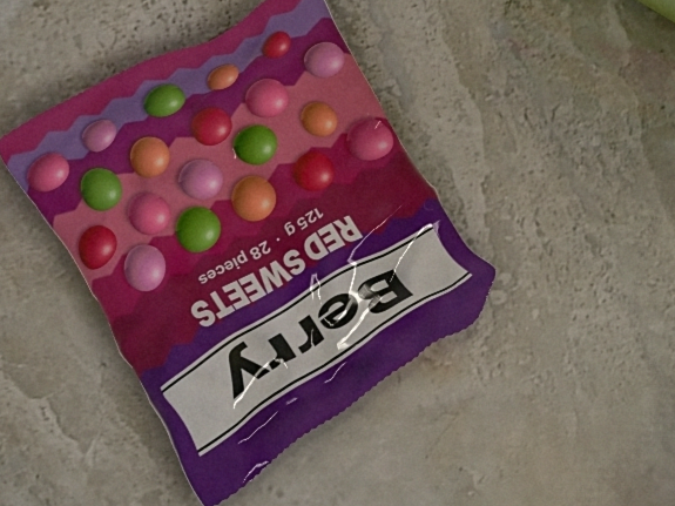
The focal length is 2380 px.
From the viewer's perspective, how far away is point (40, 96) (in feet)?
2.96

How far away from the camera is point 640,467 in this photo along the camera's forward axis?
2.879ft

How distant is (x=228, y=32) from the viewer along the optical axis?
34.96 inches

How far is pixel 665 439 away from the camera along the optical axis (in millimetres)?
879

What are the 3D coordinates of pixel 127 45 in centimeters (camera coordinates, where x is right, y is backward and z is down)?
(-8.0, -90.5, -7.9)

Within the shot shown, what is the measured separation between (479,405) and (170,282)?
0.12 metres

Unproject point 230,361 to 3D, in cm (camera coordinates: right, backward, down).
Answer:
(-3.8, -85.3, 3.9)

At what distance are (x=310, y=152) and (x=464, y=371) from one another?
0.330 ft

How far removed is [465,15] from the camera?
2.969 ft

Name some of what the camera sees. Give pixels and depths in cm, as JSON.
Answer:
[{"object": "purple snack bag", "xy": [156, 193], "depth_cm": 86.1}]

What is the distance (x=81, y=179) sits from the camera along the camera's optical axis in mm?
867

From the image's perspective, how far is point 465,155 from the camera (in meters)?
0.90

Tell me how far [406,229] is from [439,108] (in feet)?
0.19

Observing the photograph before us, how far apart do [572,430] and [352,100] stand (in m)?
0.15

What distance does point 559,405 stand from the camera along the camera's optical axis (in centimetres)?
88.2
